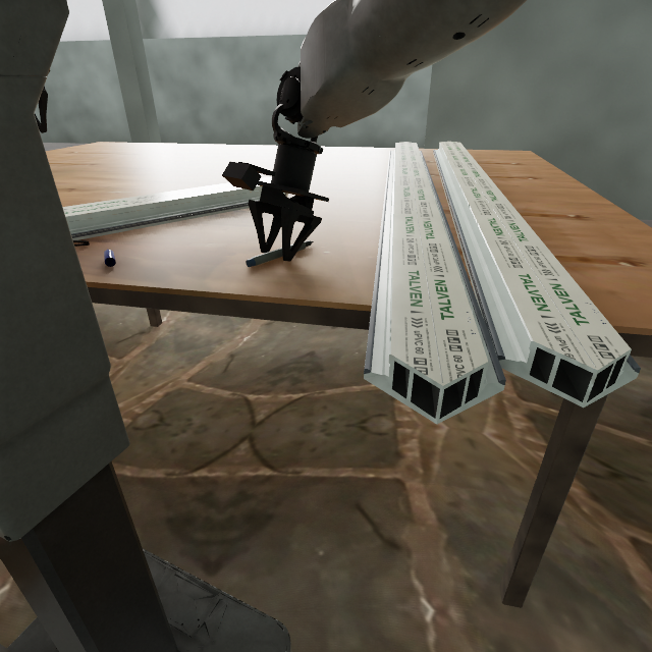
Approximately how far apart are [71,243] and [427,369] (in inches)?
13.98

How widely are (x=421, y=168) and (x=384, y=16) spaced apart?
77.6cm

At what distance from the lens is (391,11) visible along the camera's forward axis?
375 mm

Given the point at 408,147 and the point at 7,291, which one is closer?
the point at 7,291

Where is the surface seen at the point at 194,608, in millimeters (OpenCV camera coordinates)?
(-273, 584, 880)

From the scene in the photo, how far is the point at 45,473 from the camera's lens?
1.473ft

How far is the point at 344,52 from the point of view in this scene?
1.448 feet

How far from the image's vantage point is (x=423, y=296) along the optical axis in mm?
442

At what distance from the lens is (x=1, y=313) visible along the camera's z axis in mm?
368

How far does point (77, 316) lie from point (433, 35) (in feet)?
1.407

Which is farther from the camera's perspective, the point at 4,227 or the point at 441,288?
the point at 441,288

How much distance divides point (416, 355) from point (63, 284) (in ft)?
1.121

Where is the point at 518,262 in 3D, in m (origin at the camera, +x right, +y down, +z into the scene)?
(0.237, -0.079, 0.526)

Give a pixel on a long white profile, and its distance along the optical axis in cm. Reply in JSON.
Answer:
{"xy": [521, 290], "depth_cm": 45.3}

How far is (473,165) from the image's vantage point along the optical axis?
1.160 meters

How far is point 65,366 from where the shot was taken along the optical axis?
1.425 feet

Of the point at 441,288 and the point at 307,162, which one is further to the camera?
the point at 307,162

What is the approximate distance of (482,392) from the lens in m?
0.354
